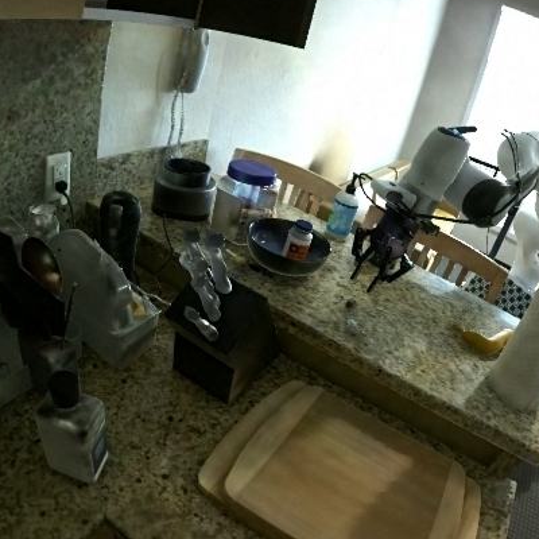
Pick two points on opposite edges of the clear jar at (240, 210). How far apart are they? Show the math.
Actual size ~ 14.4 cm
Edge pixels: (212, 205), (272, 217)
Apparent size = sqrt((272 - 212)**2 + (217 - 205)**2) = 61 px
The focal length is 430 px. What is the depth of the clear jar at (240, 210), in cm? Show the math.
Depth = focal length * actual size / apparent size = 430 * 14.4 / 61 = 101.5 cm
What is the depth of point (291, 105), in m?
1.734
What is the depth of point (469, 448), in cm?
73.2
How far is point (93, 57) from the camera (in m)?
0.819
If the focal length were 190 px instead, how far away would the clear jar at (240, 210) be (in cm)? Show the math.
Depth = focal length * actual size / apparent size = 190 * 14.4 / 61 = 44.9 cm
